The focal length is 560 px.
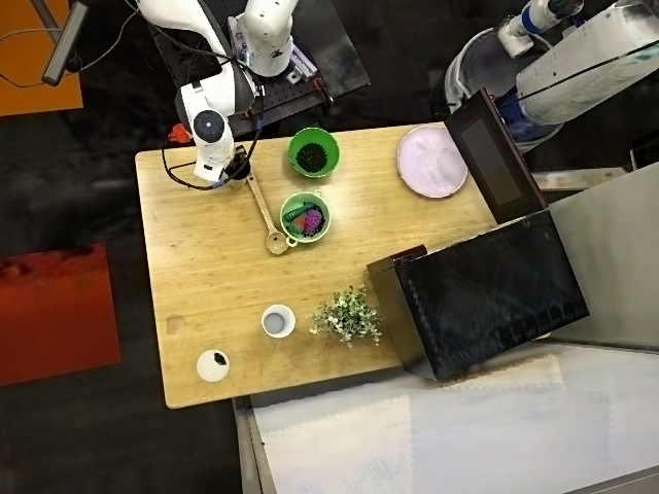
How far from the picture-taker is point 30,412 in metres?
2.248

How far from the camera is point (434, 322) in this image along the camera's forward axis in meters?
1.456

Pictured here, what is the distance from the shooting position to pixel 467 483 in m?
0.799

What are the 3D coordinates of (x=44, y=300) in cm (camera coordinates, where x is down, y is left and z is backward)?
(22.1, 118.6, -232.5)

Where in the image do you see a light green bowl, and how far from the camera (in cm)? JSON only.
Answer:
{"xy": [315, 199], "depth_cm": 172.3}

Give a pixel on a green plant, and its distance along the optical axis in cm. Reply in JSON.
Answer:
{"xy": [351, 313], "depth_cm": 151.1}

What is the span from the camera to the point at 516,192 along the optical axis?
163.6cm

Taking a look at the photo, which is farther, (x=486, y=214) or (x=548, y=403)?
(x=486, y=214)

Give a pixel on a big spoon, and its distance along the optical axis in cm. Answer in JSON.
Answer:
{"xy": [278, 249], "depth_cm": 170.0}

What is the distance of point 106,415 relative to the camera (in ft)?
7.534

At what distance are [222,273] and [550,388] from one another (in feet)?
3.091

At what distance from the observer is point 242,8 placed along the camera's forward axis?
1.827 metres

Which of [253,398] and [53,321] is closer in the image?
[253,398]

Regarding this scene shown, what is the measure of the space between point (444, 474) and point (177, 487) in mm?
1777

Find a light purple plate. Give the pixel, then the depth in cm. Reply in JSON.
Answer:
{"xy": [423, 148], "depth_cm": 184.5}

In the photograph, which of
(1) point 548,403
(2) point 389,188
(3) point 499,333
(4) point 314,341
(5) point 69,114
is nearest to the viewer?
(1) point 548,403

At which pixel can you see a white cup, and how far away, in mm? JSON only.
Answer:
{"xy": [272, 321], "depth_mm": 1660}

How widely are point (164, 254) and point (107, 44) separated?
1.418m

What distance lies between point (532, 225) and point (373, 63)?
5.059ft

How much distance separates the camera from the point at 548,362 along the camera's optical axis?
153.8 centimetres

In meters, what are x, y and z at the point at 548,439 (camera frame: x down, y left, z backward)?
(0.317, -0.359, -0.915)

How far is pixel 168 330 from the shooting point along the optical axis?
5.273ft
